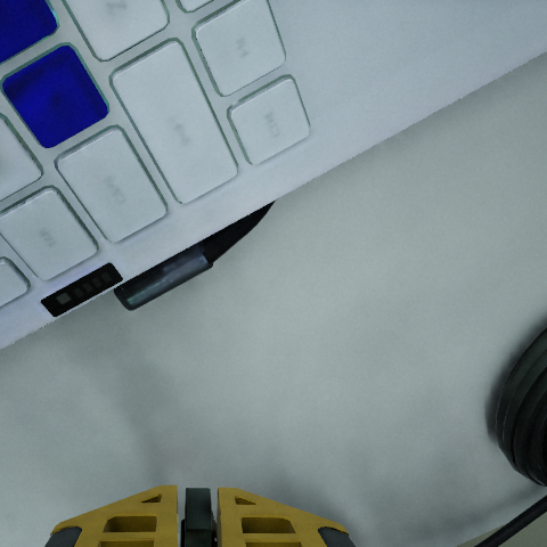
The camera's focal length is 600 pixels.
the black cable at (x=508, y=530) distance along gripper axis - 13.0 centimetres.
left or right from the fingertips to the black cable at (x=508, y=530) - Right.
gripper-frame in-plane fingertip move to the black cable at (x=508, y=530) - 16.6 centimetres right; 12.4 centimetres down.
